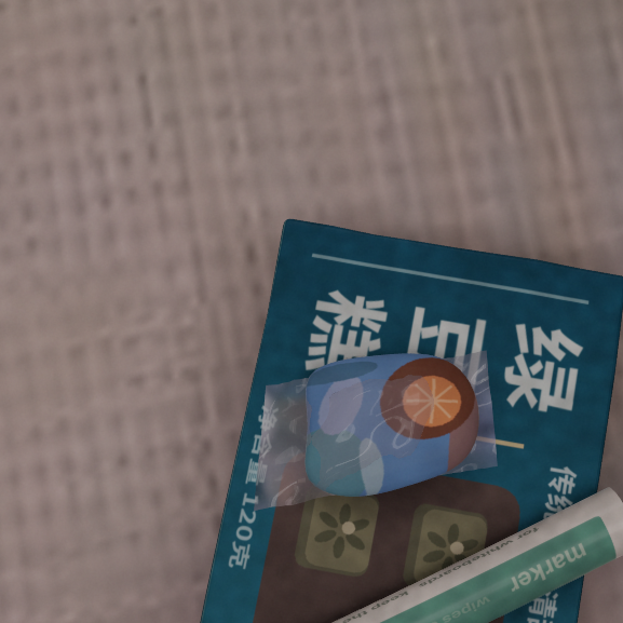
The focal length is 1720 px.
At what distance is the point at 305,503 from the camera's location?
445mm

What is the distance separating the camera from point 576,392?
1.482 ft

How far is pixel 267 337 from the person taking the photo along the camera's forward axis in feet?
1.505

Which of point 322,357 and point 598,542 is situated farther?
point 322,357

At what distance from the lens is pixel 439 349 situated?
45.6 centimetres

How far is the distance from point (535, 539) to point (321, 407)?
6.4 centimetres

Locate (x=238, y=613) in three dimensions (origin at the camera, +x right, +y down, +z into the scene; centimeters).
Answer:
(-1.9, 7.7, 43.8)

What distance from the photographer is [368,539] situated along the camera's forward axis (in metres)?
0.442

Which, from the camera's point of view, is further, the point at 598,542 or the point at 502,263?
the point at 502,263

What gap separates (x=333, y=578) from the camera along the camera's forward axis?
17.32 inches

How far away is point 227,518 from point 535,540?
0.260 feet

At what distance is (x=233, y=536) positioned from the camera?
1.454 ft

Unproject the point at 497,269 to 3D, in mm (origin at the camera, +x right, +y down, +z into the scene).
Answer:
(50, -11, 462)

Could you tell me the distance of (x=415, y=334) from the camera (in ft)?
1.501

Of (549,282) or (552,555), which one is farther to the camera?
(549,282)

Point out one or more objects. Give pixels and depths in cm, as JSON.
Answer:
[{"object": "small blue packet", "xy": [403, 418], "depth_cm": 43.8}]

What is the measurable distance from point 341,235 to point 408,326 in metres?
0.031

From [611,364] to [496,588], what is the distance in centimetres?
7.1
